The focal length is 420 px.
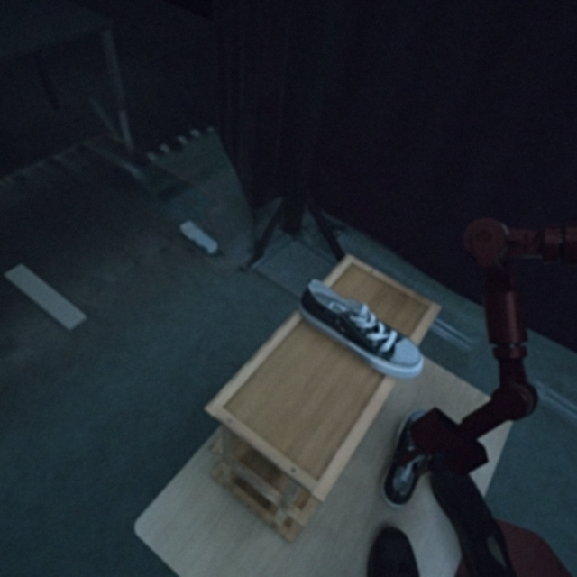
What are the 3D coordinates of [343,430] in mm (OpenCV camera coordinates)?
(89, 231, 686)

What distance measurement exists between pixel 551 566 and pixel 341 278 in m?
1.108

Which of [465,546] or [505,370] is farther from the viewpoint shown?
[465,546]

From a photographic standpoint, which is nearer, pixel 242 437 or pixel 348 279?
pixel 242 437

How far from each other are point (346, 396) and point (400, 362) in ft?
0.363

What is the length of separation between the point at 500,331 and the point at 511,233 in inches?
6.95

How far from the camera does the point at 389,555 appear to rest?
33.78 inches

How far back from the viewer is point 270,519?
91.8cm

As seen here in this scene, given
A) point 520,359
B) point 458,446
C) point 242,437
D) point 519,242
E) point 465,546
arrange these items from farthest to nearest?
1. point 465,546
2. point 458,446
3. point 520,359
4. point 519,242
5. point 242,437

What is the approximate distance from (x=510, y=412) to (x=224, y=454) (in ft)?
1.687

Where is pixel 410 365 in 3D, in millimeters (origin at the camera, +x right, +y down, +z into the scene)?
(212, 134, 731)

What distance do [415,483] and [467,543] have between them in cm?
14.9

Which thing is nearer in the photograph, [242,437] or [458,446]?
[242,437]

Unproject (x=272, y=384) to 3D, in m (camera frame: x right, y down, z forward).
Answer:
(-0.027, 0.165, 0.723)

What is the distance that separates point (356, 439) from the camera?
2.214 ft

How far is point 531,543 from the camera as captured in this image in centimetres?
126.1

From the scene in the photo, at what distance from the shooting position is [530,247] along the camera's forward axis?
70.9 centimetres

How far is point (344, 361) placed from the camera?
767mm

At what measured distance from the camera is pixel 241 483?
37.85 inches

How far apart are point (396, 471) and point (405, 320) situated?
376mm

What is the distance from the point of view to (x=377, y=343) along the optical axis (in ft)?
2.434

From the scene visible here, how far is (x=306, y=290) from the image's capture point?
0.776 meters

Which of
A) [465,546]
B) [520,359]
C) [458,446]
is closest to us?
[520,359]
